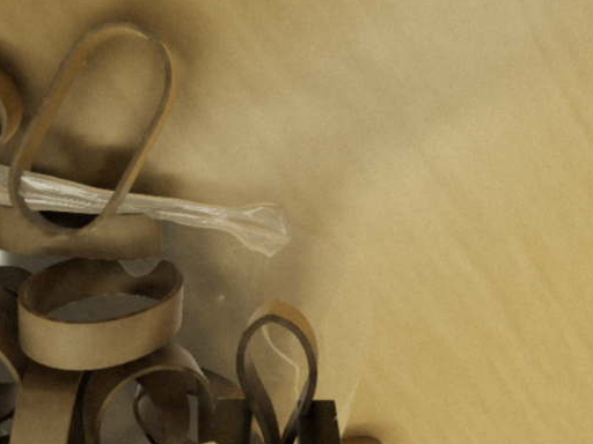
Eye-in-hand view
depth to the rubber band seen at (129, 342) (cm): 20.2
point (13, 88) observed depth (cm): 20.9
point (419, 19) camera distance (cm): 20.6
point (103, 79) depth value (cm): 21.2
point (511, 242) depth from viewpoint (cm): 22.8
point (580, 242) distance from lens (cm): 22.8
